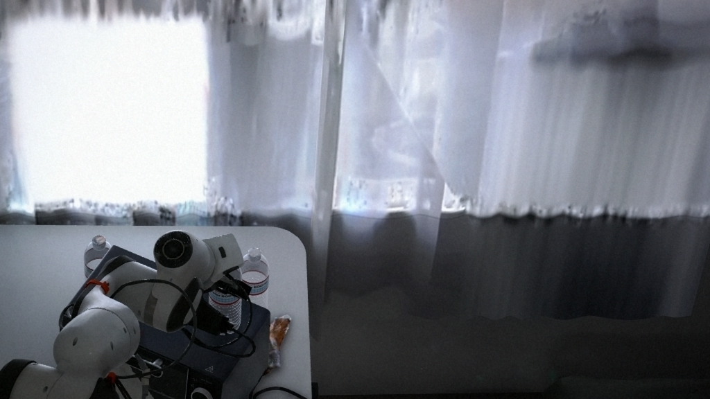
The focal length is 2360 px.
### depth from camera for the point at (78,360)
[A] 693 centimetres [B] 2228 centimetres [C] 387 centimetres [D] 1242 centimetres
C

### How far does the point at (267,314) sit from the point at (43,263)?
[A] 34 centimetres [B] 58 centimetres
B

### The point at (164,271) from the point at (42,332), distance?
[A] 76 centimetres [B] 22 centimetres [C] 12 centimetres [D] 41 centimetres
A

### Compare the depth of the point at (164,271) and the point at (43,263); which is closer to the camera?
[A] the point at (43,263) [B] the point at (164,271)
B

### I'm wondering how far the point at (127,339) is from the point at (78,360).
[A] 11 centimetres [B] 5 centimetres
A

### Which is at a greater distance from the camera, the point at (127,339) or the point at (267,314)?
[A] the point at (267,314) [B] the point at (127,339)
A

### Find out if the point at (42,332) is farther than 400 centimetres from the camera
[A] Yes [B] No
A

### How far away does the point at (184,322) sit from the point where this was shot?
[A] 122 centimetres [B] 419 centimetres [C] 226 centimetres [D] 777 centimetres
B

